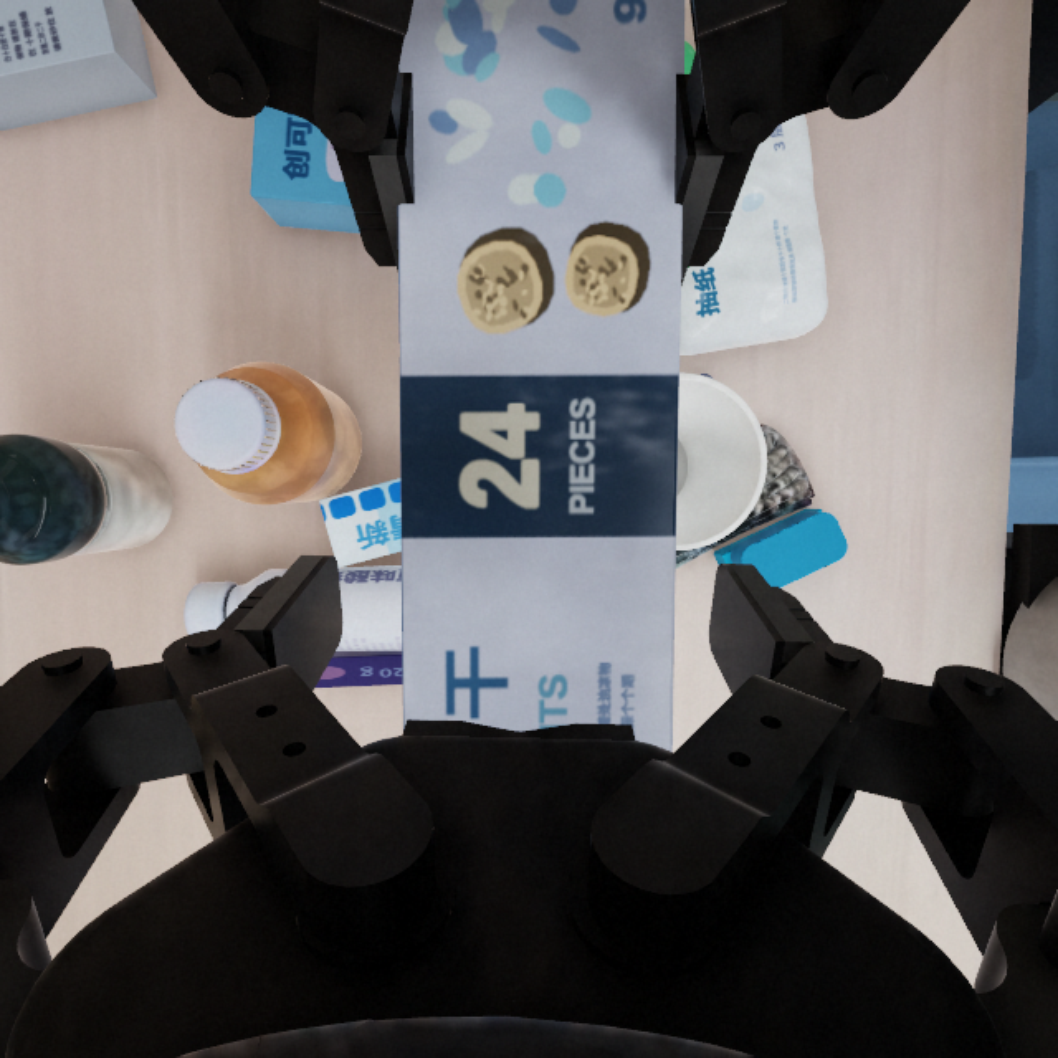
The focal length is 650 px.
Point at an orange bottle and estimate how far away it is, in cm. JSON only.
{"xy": [329, 445], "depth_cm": 32.5}
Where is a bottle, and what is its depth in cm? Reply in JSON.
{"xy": [151, 509], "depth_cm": 37.0}
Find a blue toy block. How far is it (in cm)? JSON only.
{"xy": [824, 536], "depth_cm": 36.0}
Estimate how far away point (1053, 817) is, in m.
0.07
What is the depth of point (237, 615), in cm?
12.3
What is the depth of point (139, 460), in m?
0.38
